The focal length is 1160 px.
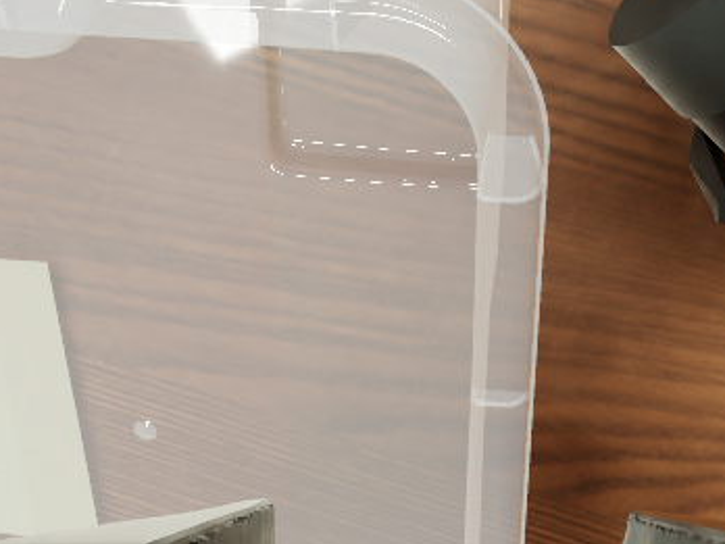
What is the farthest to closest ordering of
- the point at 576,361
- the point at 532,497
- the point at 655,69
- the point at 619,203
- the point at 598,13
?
the point at 532,497 > the point at 576,361 > the point at 619,203 > the point at 598,13 > the point at 655,69

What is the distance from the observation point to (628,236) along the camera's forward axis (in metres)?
0.335

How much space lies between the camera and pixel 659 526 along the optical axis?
0.537 ft

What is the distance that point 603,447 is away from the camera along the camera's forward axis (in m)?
0.374

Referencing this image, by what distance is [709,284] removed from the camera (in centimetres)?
33.7

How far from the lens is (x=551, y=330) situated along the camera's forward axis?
1.170 ft

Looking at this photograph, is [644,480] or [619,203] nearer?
[619,203]

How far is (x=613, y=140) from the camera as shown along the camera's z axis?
1.056ft

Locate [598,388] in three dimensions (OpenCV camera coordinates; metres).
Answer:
(0.075, 0.037, 0.363)

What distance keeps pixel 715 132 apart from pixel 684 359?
212 millimetres

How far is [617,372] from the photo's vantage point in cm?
35.8

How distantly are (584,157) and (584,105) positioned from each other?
0.016m

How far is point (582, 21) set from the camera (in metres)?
0.308

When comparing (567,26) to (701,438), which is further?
(701,438)

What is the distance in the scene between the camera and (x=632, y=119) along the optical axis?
0.318m

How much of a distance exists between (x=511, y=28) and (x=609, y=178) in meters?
0.052

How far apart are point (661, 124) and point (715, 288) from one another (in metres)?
0.055

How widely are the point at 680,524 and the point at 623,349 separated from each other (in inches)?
7.98

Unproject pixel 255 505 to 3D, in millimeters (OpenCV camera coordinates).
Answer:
(-16, 35, 175)

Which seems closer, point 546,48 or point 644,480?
point 546,48

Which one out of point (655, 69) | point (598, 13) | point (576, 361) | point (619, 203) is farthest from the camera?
point (576, 361)

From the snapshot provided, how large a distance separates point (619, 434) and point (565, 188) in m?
0.089

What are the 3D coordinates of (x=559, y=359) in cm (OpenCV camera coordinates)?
(6.2, 2.8, 36.1)
